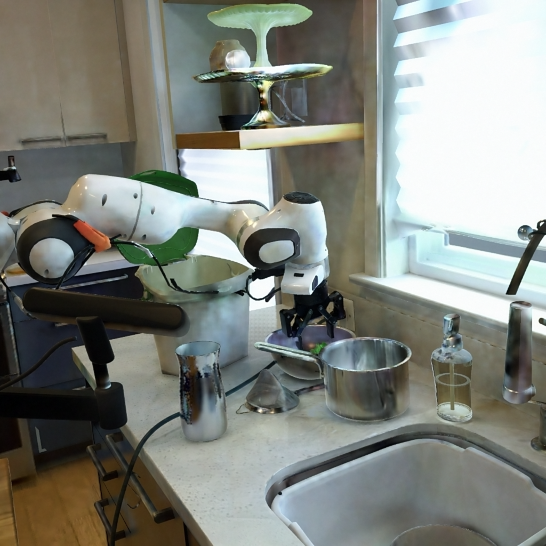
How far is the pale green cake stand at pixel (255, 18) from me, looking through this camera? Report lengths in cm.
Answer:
around 137.2 cm
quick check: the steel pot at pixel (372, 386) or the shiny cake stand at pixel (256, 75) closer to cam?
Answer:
the steel pot
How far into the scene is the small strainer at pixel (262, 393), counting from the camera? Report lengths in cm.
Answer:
around 122.7 cm
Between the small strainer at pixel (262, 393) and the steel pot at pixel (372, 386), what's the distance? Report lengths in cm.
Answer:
around 21.9 cm
